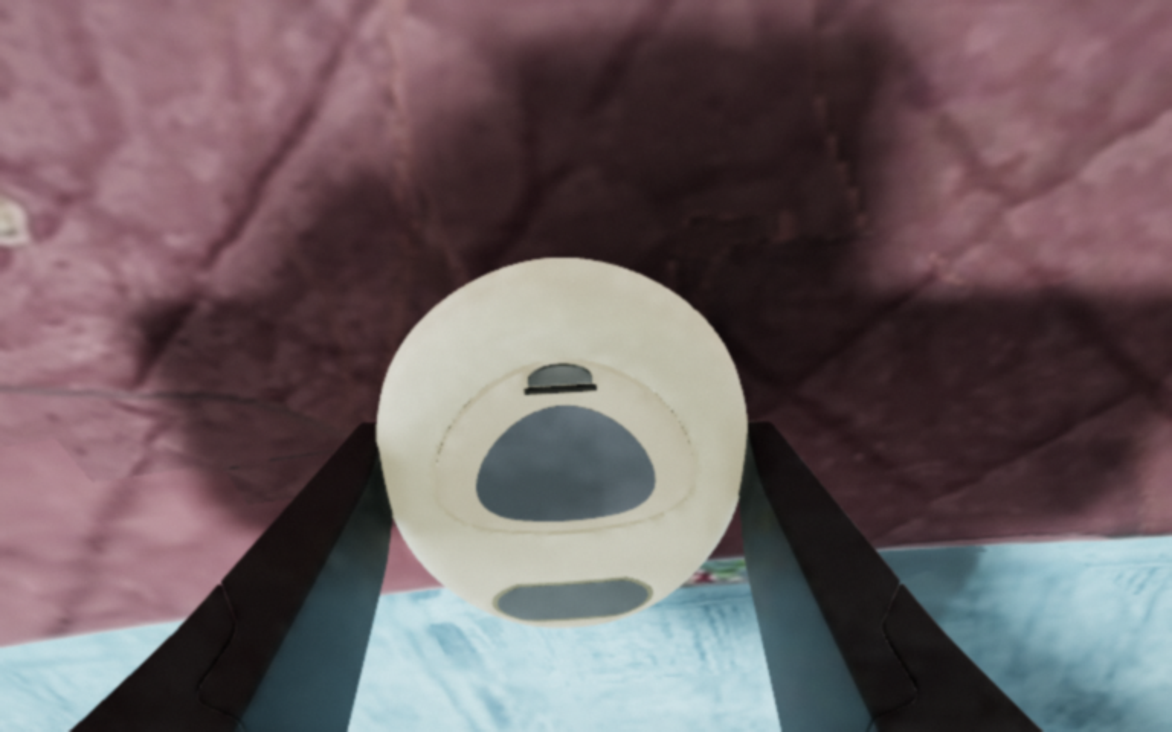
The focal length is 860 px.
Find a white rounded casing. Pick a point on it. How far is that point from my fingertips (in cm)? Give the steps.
Where the fingertips would meet: pixel (559, 443), depth ≈ 13.2 cm
White rounded casing: pixel (582, 439), depth ≈ 11.4 cm
Ahead = object depth - fingertip depth = 11.4 - 13.2 = -1.8 cm
Right of the fingertips ≈ 0.4 cm
Down from the fingertips ≈ -0.2 cm
Distance = √(ahead² + right² + down²) = √((-1.8)² + 0.4² + (-0.2)²) = 1.9 cm
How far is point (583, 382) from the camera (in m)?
0.108
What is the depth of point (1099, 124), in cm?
13.3
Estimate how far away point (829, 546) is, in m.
0.104
